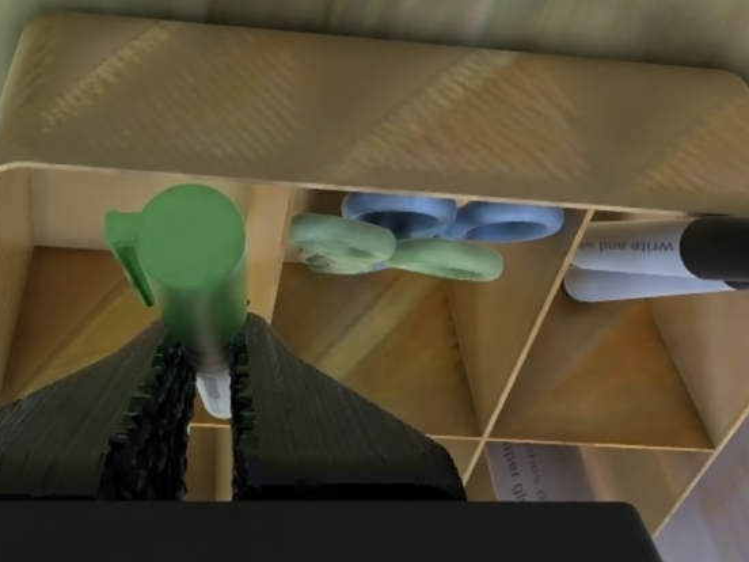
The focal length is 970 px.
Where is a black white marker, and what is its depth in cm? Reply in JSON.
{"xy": [645, 245], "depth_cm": 28.5}
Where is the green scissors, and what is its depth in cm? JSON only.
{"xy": [372, 240], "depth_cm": 25.7}
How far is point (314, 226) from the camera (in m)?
0.26
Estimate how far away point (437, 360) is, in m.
0.35
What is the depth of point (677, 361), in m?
0.37
